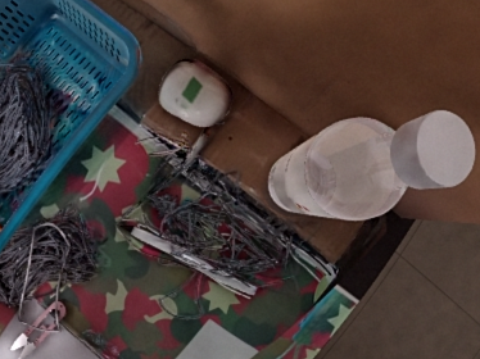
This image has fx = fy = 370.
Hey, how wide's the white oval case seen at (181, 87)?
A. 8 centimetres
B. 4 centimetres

A

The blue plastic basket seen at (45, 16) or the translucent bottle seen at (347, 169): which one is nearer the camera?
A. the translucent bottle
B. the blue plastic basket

A

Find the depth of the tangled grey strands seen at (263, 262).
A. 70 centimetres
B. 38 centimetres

B

